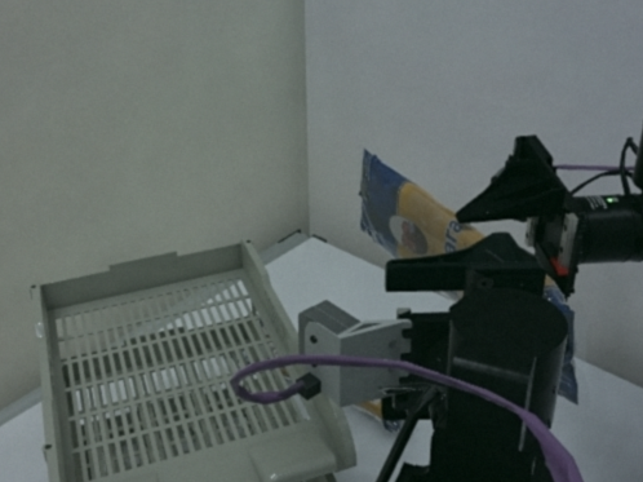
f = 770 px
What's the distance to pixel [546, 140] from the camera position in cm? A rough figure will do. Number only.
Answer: 101
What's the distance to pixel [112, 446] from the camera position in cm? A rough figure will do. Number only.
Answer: 95
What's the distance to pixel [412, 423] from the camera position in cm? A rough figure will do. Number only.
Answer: 41
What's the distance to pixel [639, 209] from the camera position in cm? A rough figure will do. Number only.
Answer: 64
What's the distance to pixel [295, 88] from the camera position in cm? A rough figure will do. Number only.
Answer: 126
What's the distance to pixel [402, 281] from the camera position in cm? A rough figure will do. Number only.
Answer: 50
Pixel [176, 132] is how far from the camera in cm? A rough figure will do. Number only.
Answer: 109
